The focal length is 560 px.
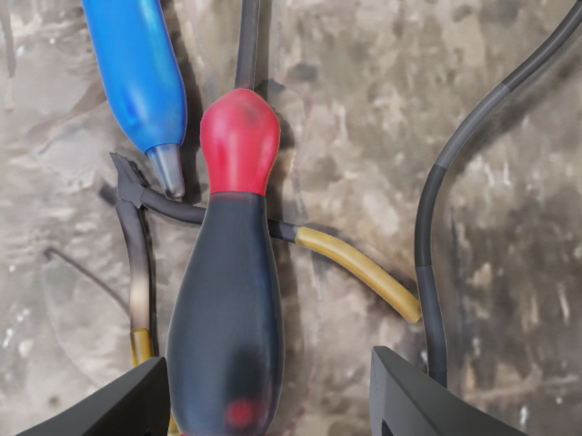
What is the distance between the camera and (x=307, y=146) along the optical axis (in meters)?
0.199

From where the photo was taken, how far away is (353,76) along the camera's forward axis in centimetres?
20.5

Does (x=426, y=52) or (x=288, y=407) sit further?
(x=426, y=52)

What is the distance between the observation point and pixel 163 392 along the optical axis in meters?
0.108

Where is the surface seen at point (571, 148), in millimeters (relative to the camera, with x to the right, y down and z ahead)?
(100, -25, 198)

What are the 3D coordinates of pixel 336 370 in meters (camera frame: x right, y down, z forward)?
(0.015, 0.050, 0.183)

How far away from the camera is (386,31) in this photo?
208mm

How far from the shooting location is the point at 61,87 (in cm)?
20.6

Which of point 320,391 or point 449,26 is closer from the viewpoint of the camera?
point 320,391

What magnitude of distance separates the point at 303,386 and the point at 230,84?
0.110 meters

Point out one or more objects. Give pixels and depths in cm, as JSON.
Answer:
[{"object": "blue solder sucker", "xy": [151, 89], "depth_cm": 17.9}, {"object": "yellow handled side cutters", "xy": [128, 222], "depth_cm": 18.9}, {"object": "dark power cord", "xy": [555, 42], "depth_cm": 16.2}]

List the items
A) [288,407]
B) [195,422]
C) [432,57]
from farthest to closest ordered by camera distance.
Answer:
[432,57] → [288,407] → [195,422]

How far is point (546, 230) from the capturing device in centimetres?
19.2

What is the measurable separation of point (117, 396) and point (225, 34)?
0.514 feet

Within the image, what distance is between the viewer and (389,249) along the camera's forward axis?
0.191 m

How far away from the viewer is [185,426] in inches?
6.04

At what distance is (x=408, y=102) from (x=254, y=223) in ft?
0.253

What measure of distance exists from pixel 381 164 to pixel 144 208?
8.5 cm
